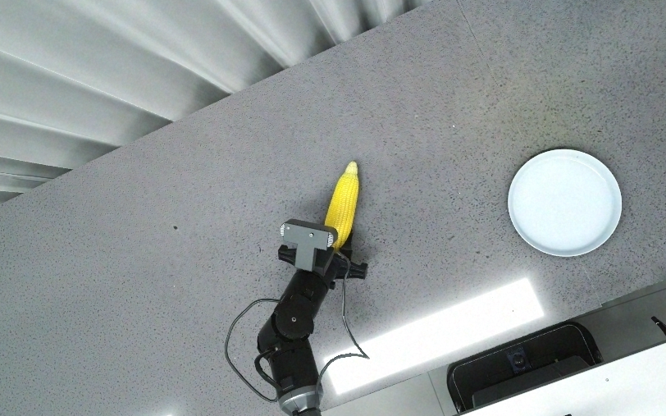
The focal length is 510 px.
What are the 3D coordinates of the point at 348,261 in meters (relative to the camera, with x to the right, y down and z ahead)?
(0.022, 0.076, 0.727)

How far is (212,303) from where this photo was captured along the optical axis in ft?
3.018

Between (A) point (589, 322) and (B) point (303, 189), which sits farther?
(A) point (589, 322)

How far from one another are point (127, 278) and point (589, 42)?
90.6 cm

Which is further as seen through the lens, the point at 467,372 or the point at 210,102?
the point at 467,372

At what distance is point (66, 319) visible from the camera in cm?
98.3

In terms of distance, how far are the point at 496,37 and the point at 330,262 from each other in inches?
18.36

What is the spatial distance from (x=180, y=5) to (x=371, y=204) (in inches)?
16.70

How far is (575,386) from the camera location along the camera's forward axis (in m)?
0.882

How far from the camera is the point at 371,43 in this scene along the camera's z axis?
0.875m

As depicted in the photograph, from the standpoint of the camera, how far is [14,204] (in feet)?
3.342

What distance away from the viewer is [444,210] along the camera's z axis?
2.746 ft

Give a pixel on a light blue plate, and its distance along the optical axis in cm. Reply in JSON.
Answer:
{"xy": [554, 203], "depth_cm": 79.7}

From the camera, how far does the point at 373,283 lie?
858mm

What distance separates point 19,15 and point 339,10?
0.434 m

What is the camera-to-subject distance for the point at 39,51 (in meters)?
0.642

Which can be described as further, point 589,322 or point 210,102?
point 589,322

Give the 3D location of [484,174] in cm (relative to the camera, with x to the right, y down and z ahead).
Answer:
(25.0, -5.6, 82.5)
